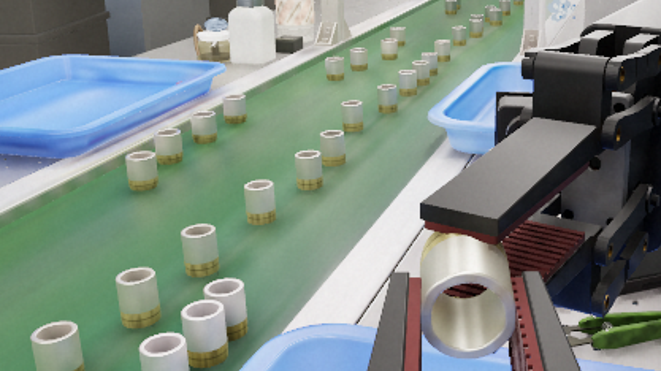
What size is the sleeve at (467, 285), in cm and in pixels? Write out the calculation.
Physical size ≈ 3.0 cm
Opposite edges: (467, 236), (467, 359)
Apparent size = 359 − 236 = 123 px
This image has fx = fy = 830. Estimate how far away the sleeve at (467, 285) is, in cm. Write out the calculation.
Distance from the camera = focal length × physical size / apparent size = 830 × 3.0 / 123 = 20.2 cm
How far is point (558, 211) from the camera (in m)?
0.315
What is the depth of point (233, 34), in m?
1.203
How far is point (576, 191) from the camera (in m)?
0.310
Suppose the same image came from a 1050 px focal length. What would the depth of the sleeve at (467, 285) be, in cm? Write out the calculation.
Distance from the camera = focal length × physical size / apparent size = 1050 × 3.0 / 123 = 25.6 cm
